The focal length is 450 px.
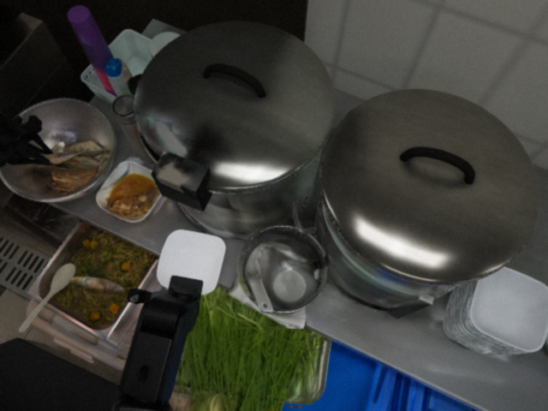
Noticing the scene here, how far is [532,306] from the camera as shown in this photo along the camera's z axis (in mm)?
927

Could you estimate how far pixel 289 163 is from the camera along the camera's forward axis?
827mm

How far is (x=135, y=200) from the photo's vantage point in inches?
45.45

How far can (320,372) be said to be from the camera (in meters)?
1.14

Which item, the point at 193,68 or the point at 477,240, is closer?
the point at 477,240

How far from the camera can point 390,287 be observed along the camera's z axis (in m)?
0.87

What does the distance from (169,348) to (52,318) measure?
2.267ft

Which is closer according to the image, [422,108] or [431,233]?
[431,233]

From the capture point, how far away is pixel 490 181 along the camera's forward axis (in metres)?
0.79

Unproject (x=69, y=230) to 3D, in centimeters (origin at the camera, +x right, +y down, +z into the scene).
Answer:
(-75.8, 9.4, 167.3)

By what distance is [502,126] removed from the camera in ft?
2.83

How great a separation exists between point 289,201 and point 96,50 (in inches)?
24.33

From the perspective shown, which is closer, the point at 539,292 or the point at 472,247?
the point at 472,247

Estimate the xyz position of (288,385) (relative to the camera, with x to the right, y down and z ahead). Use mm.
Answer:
(37, 449, 1123)

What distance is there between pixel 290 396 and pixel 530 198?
71.7cm

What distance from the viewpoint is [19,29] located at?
132.8 cm

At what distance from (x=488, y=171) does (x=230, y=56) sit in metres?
0.53
